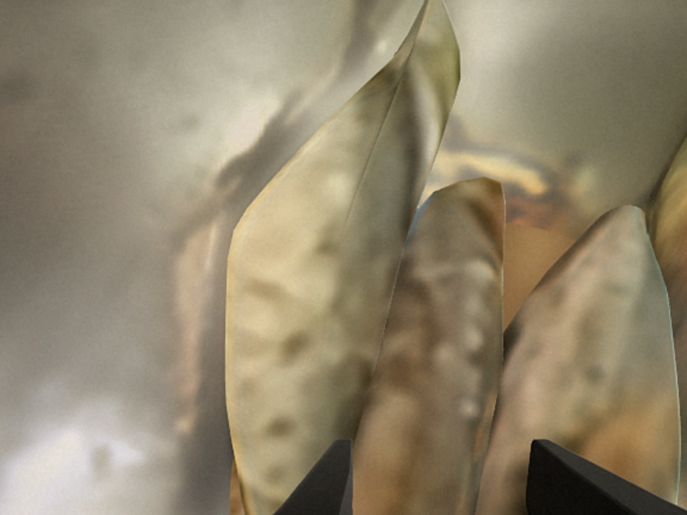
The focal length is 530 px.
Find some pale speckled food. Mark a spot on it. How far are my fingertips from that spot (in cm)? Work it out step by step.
Where the fingertips would meet: pixel (440, 469), depth ≈ 9.6 cm
Pale speckled food: pixel (333, 312), depth ≈ 11.5 cm
Ahead = object depth - fingertip depth = 11.5 - 9.6 = 1.9 cm
Right of the fingertips ≈ -2.1 cm
Down from the fingertips ≈ -2.7 cm
Total distance = √(ahead² + right² + down²) = √(1.9² + (-2.1)² + (-2.7)²) = 3.9 cm
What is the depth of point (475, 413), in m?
0.11
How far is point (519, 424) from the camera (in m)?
0.11
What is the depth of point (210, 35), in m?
0.13
